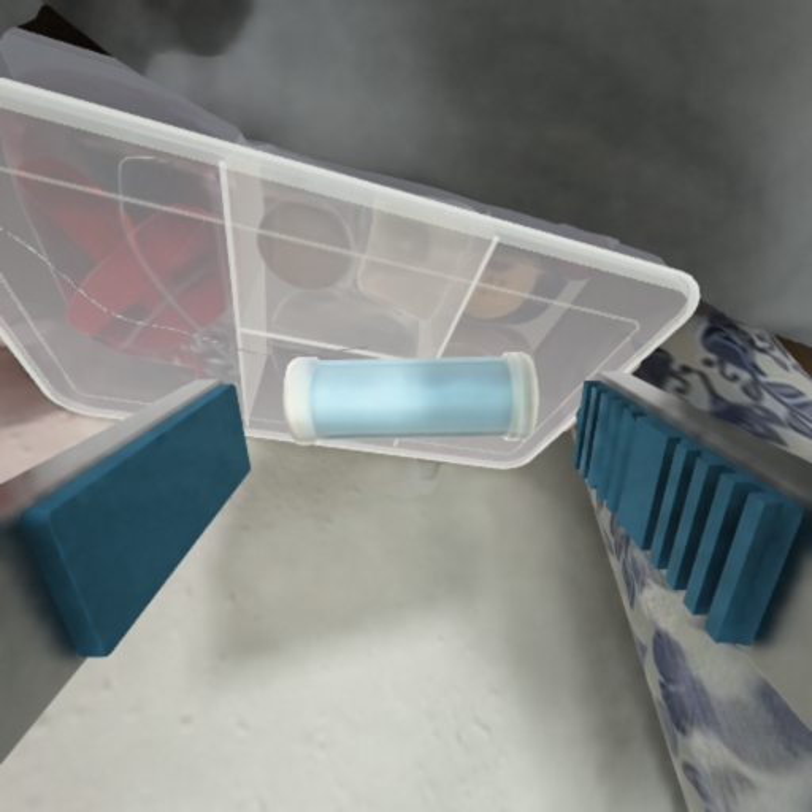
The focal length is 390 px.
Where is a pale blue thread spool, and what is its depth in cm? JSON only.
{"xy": [495, 389], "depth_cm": 9.1}
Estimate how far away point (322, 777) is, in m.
0.095
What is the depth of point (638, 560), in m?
0.110
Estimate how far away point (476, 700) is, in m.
0.113
